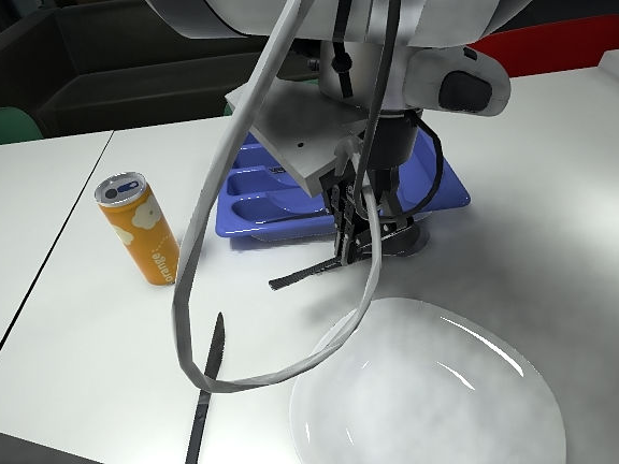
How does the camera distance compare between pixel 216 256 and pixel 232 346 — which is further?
pixel 216 256

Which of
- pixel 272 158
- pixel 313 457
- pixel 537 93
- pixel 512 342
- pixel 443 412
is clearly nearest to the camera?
pixel 313 457

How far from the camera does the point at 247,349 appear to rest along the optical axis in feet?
1.340

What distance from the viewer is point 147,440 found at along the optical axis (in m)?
0.348

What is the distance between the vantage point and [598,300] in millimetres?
426

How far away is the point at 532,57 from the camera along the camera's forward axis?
3.286ft

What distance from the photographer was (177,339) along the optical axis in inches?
3.96

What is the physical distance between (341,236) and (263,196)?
193 mm

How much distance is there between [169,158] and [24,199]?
26.5 centimetres

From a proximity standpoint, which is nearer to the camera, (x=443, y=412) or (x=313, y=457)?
(x=313, y=457)

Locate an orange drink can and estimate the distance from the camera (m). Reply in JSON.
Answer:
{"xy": [132, 209], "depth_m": 0.386}

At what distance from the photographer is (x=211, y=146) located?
0.716 meters

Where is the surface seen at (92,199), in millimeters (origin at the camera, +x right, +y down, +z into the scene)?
(-381, -57, 624)

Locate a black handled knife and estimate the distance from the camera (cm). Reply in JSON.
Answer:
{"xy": [196, 431], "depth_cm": 34.8}

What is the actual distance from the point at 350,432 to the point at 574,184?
0.495 m

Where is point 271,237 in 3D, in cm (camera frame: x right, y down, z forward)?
(-5.5, 0.9, 51.4)

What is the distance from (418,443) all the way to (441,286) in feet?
0.600

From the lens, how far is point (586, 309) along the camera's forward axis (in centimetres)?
41.8

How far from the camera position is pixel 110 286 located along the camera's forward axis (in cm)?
48.5
